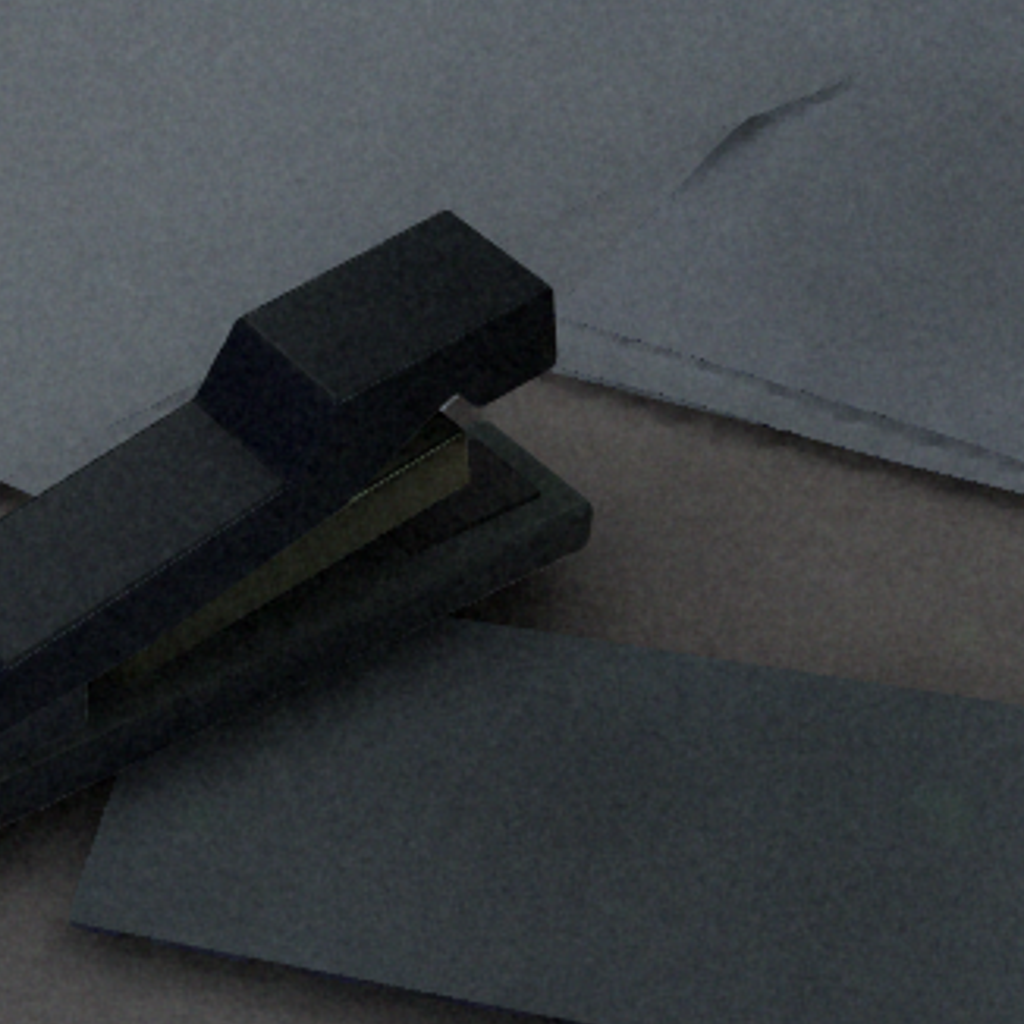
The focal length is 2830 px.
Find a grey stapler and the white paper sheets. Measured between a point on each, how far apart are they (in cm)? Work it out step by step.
Grey stapler: pixel (174, 642), depth ≈ 44.2 cm
White paper sheets: pixel (318, 48), depth ≈ 62.2 cm
Offset across the image ≈ 12.2 cm
Depth offset = 62.2 - 44.2 = 18.0 cm
Distance = sqrt(offset across the image^2 + depth offset^2) = sqrt(12.2^2 + 18.0^2) = 21.7 cm
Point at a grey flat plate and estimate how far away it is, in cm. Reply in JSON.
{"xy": [601, 840], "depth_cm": 44.0}
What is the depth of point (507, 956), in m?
0.420
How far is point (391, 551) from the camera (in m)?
0.472
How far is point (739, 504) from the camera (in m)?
0.518
